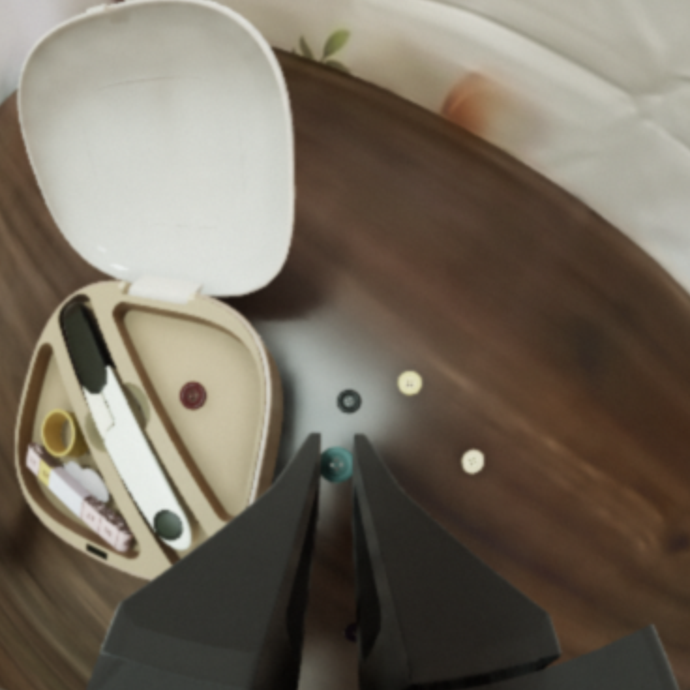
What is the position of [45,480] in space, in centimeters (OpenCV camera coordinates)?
(-12.6, 6.4, 11.8)

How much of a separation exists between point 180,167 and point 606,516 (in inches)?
10.37

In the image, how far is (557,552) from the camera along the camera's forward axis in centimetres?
15.1

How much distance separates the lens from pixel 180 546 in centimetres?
11.2

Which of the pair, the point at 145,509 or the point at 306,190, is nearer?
the point at 145,509

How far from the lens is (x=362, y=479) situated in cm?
7.7

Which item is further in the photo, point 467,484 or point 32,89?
point 467,484

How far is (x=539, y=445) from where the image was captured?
16.6 centimetres

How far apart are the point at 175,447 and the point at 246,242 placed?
0.083 metres

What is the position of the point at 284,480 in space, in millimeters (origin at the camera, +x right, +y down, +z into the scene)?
(-12, 28, 74)

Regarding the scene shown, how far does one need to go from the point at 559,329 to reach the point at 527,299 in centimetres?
2.5

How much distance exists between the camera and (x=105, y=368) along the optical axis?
0.421 ft

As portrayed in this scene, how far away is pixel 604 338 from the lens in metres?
0.181

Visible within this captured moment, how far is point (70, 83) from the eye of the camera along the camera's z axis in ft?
0.286

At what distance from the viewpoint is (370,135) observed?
21.5 centimetres

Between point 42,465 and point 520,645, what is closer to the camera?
point 520,645

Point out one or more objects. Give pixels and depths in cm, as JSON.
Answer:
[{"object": "yellow ring thimble", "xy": [53, 437], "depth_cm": 12.4}, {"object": "light blue button", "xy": [342, 452], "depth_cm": 10.9}, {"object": "folded tape measure", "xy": [105, 527], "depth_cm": 11.4}, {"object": "white thread snips", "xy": [162, 501], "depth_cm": 11.6}]

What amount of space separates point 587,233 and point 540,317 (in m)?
0.077
